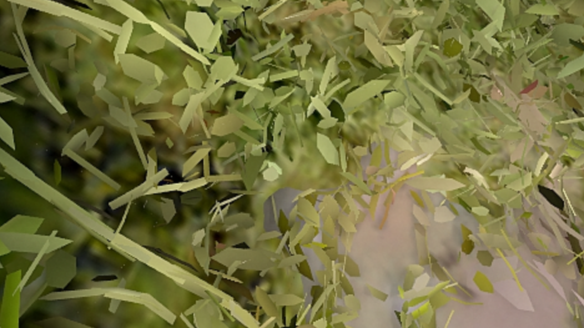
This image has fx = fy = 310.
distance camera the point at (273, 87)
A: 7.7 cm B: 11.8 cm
B
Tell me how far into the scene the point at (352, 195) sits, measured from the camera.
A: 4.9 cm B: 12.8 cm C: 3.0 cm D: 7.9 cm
B
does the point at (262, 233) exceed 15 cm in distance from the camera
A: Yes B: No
B
